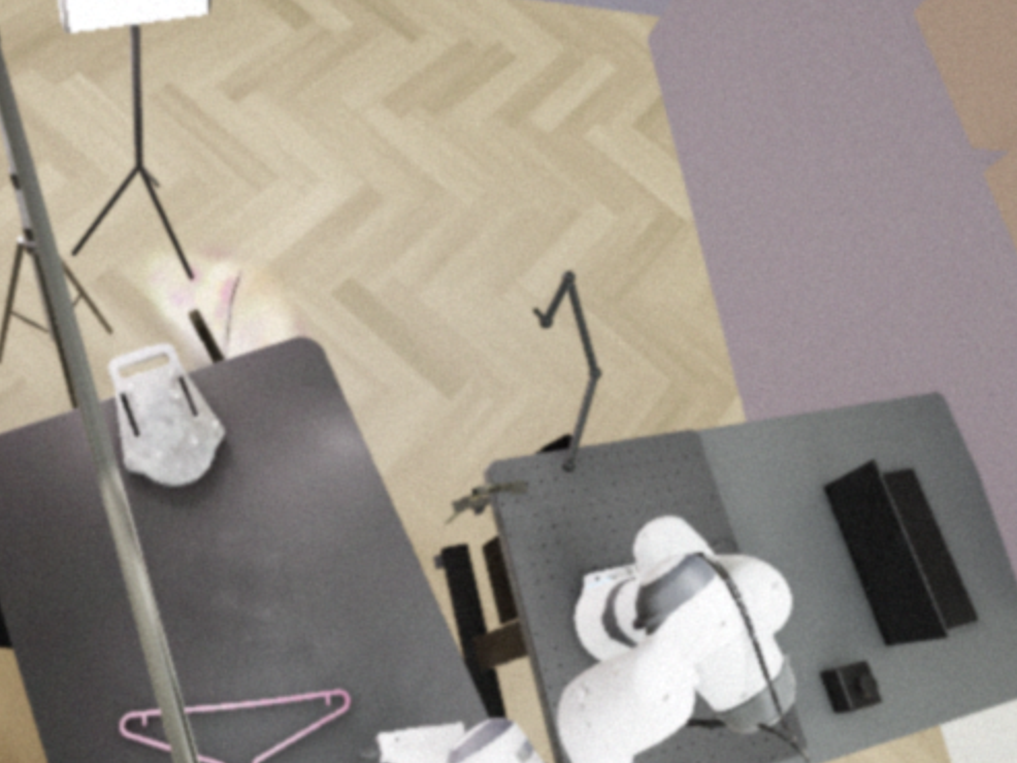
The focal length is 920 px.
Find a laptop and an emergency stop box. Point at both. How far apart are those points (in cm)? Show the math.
Laptop: pixel (894, 561), depth ≈ 180.9 cm
Emergency stop box: pixel (859, 689), depth ≈ 176.1 cm
Gap across the image ≈ 24.7 cm
Depth gap = 180.9 − 176.1 = 4.8 cm
Straight-line distance = √(gap across the image² + depth gap²) = √(24.7² + 4.8²) = 25.2 cm
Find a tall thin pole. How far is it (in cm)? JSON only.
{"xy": [52, 260], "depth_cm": 107.9}
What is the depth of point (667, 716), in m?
1.06
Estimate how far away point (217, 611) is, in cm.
165.3
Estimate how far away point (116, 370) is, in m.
1.78
